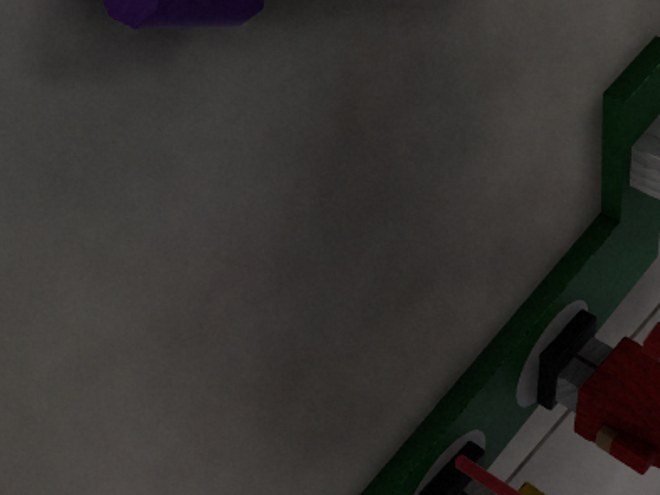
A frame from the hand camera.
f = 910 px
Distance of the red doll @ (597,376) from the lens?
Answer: Close to 30.6 centimeters.
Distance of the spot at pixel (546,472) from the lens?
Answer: Close to 41.8 centimeters.
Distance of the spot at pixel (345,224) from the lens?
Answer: Close to 20.3 centimeters.
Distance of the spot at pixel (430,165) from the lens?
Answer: Close to 21.8 centimeters.
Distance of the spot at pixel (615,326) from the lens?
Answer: Close to 39.6 centimeters.
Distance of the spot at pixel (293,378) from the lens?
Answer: Close to 21.7 centimeters.
